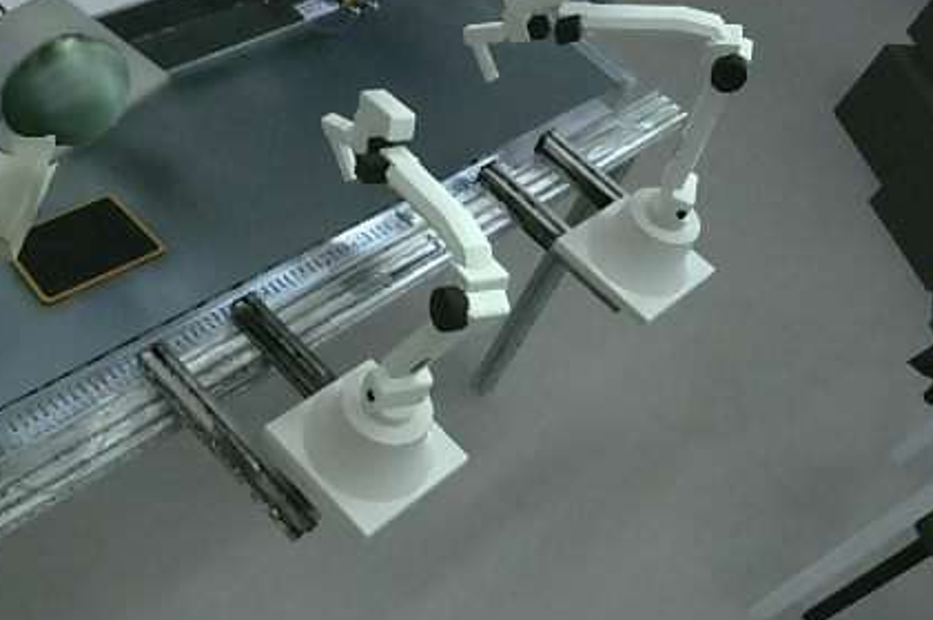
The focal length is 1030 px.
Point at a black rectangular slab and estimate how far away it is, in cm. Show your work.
Pixel: (65, 271)
Opposite edges: (19, 275), (139, 221)
Size in pixels = √((139 − 19)² + (275 − 221)²) = 132 px
Physical size ≈ 15.2 cm
Depth = focal length × physical size ÷ size in pixels = 1030 × 15.2 ÷ 132 = 118.6 cm
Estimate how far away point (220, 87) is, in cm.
132.8
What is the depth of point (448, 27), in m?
1.507
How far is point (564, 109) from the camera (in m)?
1.462
